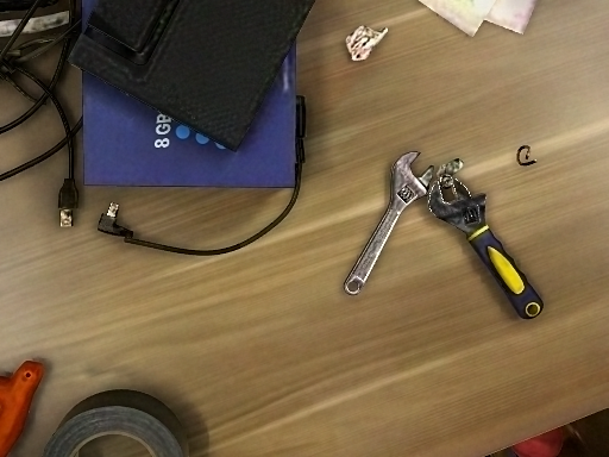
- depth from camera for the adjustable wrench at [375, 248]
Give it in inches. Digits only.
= 26.3
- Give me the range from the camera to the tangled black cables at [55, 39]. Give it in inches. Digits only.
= 23.8
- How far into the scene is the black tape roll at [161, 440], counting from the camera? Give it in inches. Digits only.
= 24.2
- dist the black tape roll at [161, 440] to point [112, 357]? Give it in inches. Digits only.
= 3.7
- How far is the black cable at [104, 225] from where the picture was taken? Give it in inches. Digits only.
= 24.9
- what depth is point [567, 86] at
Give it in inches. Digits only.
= 27.0
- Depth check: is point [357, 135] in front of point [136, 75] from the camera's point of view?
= nope
